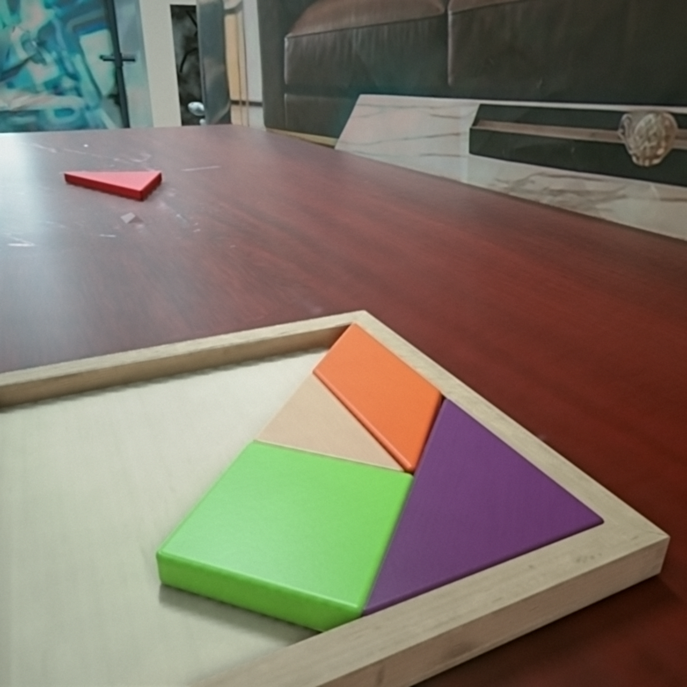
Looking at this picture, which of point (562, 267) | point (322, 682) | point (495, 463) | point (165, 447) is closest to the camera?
point (322, 682)

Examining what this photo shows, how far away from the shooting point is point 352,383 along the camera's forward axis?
21.3 centimetres

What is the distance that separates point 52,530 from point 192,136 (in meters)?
0.917

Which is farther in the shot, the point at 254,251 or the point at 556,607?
the point at 254,251

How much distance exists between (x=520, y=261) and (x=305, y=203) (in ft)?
0.724

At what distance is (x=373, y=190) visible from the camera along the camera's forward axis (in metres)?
0.593

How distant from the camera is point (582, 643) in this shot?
13.5 cm

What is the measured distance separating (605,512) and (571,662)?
3.9 centimetres

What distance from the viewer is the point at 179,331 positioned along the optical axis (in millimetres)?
286

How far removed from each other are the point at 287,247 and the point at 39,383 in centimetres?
22.3

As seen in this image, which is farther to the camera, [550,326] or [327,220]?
[327,220]

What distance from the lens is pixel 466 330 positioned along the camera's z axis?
0.290 metres

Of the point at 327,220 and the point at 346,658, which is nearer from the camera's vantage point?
the point at 346,658

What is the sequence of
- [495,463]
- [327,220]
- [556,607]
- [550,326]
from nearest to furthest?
[556,607], [495,463], [550,326], [327,220]

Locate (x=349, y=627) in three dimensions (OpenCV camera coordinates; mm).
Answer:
(1, 56, 123)

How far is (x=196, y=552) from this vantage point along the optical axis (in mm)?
140

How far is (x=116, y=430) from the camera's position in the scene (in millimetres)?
202

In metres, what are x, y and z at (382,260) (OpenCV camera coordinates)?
(0.025, -0.052, 0.389)

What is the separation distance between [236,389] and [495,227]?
0.303m

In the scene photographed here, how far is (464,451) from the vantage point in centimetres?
17.7

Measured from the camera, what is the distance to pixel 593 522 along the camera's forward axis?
0.494 feet

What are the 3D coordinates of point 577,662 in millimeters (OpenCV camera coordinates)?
(49, 67, 131)

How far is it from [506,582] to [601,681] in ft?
0.085
